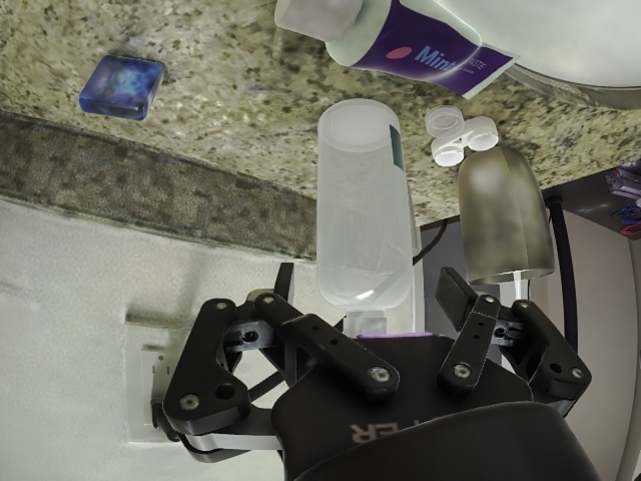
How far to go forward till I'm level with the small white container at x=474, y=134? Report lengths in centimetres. Roughly 3.8 cm ahead of the tips.
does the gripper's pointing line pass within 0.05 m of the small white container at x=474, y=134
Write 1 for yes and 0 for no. 0
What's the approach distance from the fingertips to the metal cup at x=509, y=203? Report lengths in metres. 0.026 m or so.
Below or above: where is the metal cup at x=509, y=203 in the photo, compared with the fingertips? In the photo, the metal cup at x=509, y=203 is above the fingertips.
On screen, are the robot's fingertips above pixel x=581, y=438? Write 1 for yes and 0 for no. 1.
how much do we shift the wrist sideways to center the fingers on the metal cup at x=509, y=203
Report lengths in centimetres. Looks like 11.5 cm right.
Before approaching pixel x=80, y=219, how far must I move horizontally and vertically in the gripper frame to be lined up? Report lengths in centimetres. It's 22.8 cm left and 3.0 cm up.
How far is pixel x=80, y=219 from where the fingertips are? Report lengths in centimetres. 23.1 cm in a straight line.
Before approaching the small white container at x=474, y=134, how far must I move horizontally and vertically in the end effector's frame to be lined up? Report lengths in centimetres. You'd move 8.4 cm right and 8.7 cm up.
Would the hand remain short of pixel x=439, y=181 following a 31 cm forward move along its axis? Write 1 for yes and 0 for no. 0
